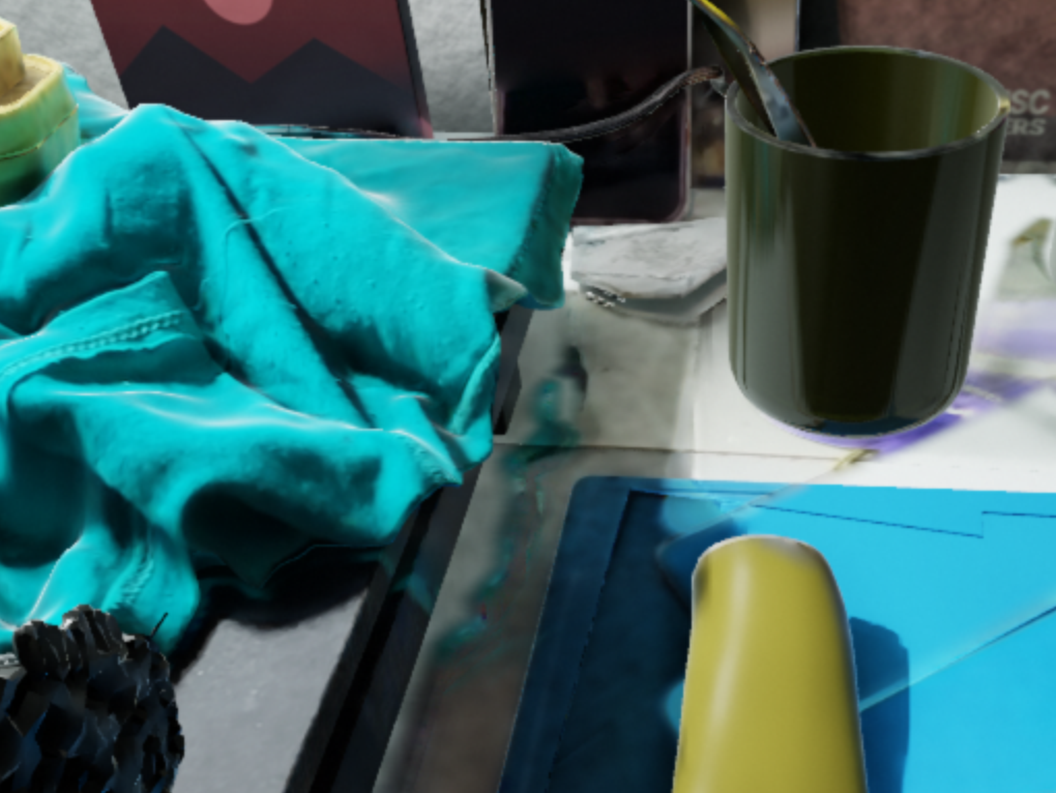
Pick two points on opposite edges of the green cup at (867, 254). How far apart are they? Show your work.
Real size ~ 12.6 cm
Opposite edges: (867, 45), (867, 438)
Apparent size = 438 - 45 = 393 px
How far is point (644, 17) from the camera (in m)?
0.436
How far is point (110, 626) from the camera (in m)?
0.090
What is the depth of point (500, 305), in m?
0.260
